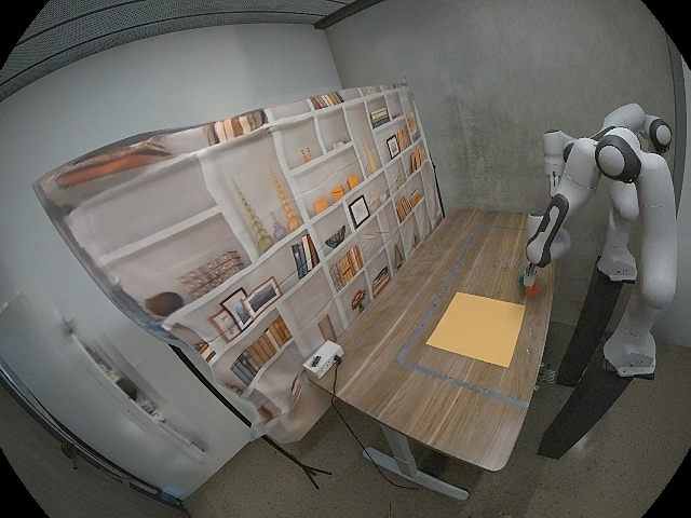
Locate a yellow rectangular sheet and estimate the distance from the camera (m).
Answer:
(473, 319), 0.912 m

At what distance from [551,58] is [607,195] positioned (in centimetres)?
82.2

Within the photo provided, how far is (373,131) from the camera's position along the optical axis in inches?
41.57

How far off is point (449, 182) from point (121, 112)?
1.933 meters

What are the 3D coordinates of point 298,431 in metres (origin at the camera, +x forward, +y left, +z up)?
(0.923, 0.188, -0.689)

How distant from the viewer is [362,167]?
1.010 metres

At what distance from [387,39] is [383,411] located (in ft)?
6.520

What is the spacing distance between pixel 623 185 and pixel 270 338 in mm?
1446

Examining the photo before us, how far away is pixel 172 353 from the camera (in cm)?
113.2

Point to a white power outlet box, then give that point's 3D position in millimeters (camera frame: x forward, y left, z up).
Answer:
(312,367), at (887, 114, -377)

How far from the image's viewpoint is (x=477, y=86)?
47.82 inches

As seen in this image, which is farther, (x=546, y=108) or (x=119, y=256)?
(x=546, y=108)

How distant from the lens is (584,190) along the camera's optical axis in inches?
19.39

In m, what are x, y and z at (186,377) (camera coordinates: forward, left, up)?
(1.193, 0.860, -0.638)

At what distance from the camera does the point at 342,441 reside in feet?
4.656

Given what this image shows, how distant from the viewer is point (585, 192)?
1.621 feet

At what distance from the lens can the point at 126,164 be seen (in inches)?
16.26

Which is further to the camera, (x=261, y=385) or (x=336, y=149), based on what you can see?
(x=336, y=149)

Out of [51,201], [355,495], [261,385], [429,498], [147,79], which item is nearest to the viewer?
[51,201]
